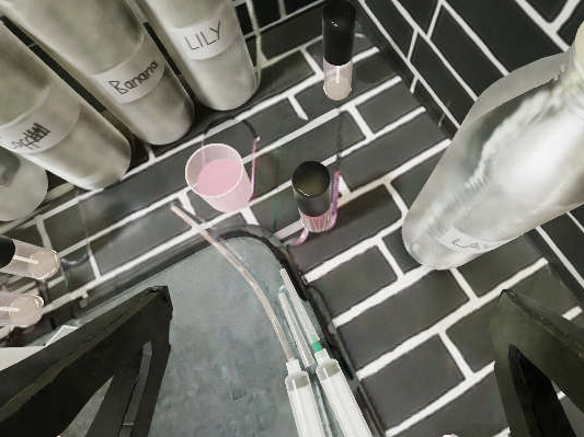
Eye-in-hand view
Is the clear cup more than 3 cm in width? Yes.
